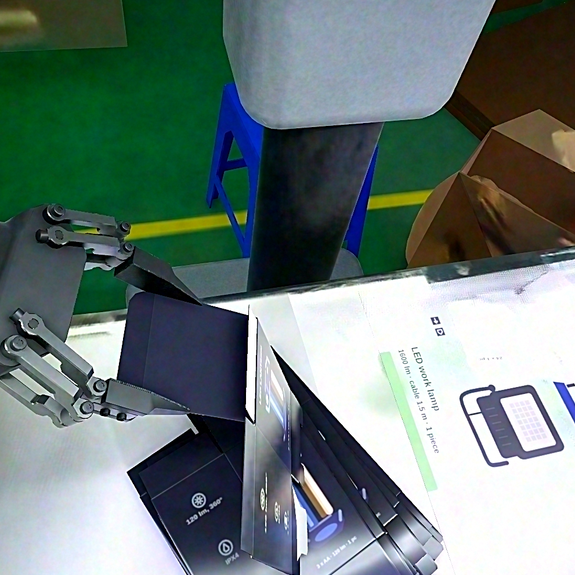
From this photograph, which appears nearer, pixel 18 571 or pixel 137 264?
pixel 137 264

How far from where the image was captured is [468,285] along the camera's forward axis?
27.12 inches

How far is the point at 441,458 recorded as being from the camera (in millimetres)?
572

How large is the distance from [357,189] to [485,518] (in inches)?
14.80

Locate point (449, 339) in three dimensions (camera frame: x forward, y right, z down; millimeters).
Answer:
(646, 189, 61)

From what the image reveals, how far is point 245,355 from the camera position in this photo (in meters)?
0.364

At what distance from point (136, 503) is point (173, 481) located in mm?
50

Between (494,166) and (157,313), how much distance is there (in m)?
1.135

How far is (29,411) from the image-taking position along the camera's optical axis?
54.8 centimetres

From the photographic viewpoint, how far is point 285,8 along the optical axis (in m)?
0.400

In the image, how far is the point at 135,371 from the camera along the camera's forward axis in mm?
322

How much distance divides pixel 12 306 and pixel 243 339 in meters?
0.152

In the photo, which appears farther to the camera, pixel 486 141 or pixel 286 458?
pixel 486 141

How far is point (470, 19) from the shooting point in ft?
1.450

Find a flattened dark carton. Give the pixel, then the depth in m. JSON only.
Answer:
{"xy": [434, 550], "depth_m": 0.519}

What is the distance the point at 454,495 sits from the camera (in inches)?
21.80

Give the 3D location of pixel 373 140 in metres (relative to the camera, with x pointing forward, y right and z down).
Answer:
(0.580, 0.090, -0.155)

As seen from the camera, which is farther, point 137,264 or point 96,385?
point 137,264

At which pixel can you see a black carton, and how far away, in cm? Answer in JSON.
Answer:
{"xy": [224, 376], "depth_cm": 34.9}
